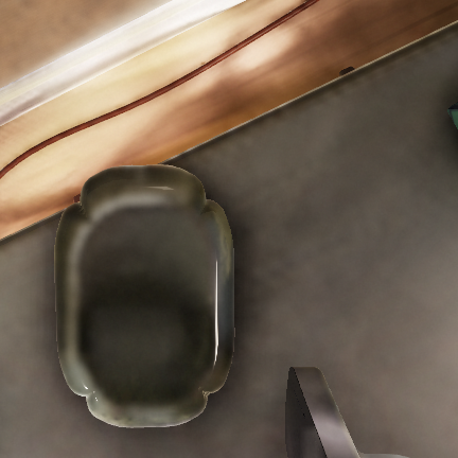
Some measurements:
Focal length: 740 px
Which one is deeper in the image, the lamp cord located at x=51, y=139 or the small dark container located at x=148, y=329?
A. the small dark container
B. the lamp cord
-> B
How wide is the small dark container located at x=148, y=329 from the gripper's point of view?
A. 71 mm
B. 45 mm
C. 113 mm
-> B
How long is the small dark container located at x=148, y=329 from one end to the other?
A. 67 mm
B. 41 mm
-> A
